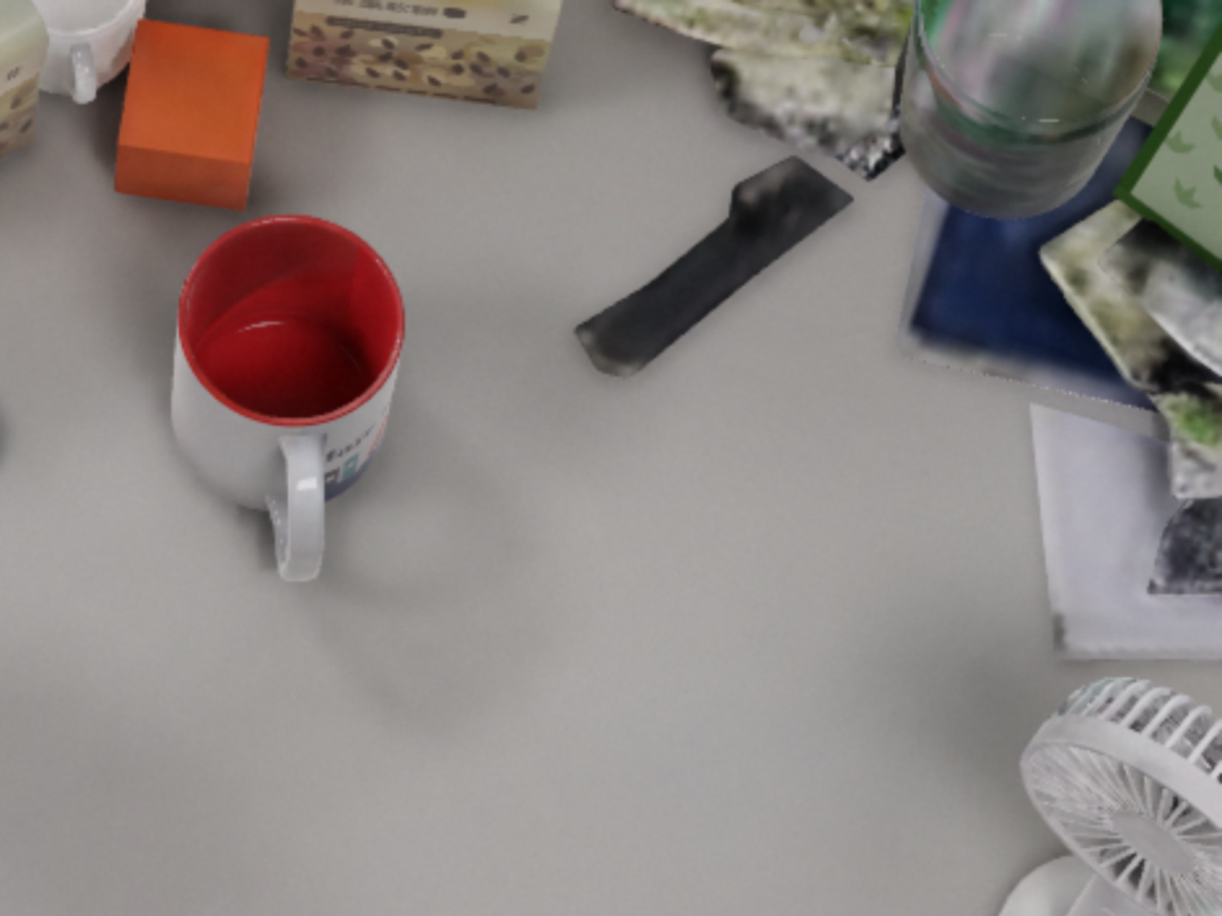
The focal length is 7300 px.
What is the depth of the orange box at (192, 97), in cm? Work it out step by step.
Physical size ≈ 6.8 cm
Edges: (178, 202), (203, 28)
Size in pixels = √((203 - 178)² + (202 - 28)²) = 176 px
Distance from the camera = focal length · physical size / size in pixels = 7300 · 6.8 / 176 = 282.0 cm
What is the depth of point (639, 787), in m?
2.691
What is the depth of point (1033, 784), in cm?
254.9
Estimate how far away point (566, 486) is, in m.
2.730
